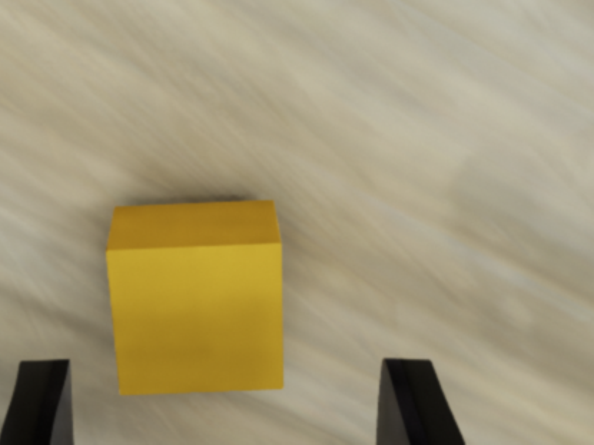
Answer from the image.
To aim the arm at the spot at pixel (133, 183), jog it 1.7 centimetres to the left and 1.5 centimetres up.
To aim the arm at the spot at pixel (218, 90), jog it 0.0 centimetres to the left and 3.5 centimetres up.
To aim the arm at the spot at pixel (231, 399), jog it 0.3 centimetres to the right and 3.8 centimetres down.
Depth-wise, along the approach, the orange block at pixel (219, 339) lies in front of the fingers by 2.7 centimetres.
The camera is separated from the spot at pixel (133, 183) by 19.1 centimetres.
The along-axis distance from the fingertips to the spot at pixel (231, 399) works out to 5.2 centimetres.
